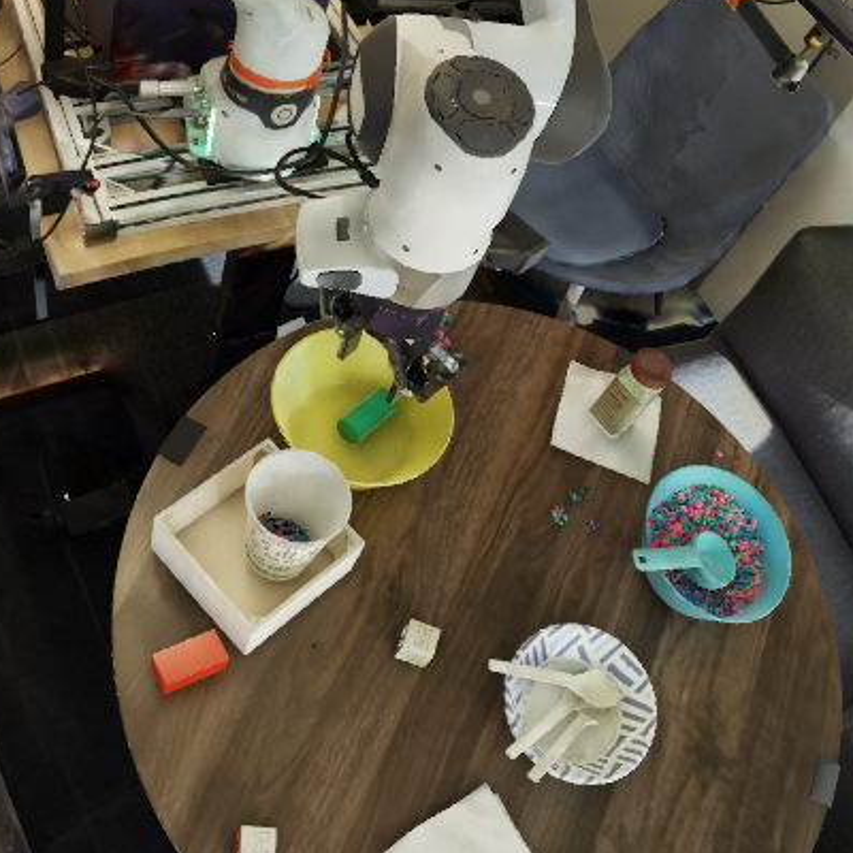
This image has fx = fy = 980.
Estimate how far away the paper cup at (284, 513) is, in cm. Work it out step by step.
Real size ≈ 8.6 cm
Opposite edges: (247, 513), (349, 513)
Apparent size = 349 - 247 = 102 px
Distance from the camera = focal length · real size / apparent size = 980 · 8.6 / 102 = 82.6 cm
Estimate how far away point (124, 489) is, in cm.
185.6
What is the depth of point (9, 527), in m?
1.874
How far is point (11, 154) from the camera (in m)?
1.109
